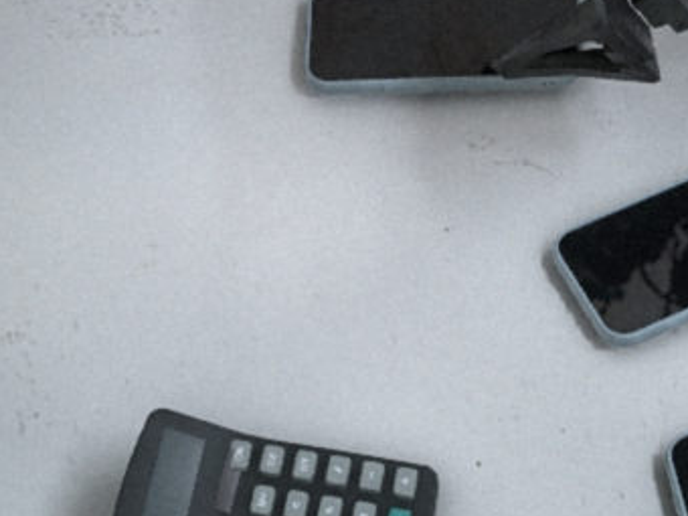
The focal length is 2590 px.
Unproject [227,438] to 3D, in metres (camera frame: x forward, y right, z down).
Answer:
(1.238, -0.055, 0.086)

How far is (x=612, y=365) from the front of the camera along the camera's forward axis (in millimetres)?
1274

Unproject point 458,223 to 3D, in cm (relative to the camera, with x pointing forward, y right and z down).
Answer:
(133.2, 5.9, -1.8)

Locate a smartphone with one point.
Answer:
(432,37)

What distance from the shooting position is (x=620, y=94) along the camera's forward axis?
137.1 cm

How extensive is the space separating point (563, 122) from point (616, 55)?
9.9cm

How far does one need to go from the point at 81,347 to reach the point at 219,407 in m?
0.082

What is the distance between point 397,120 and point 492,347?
15.4 centimetres

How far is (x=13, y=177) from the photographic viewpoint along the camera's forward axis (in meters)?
1.378

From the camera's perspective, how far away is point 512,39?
138.7 centimetres

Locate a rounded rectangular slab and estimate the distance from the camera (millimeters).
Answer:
[369, 86], 1379 millimeters

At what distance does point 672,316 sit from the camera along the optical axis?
4.176 feet

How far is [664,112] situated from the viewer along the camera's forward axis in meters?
1.362

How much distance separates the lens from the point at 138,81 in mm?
1407

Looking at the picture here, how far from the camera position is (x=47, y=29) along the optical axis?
4.710 ft
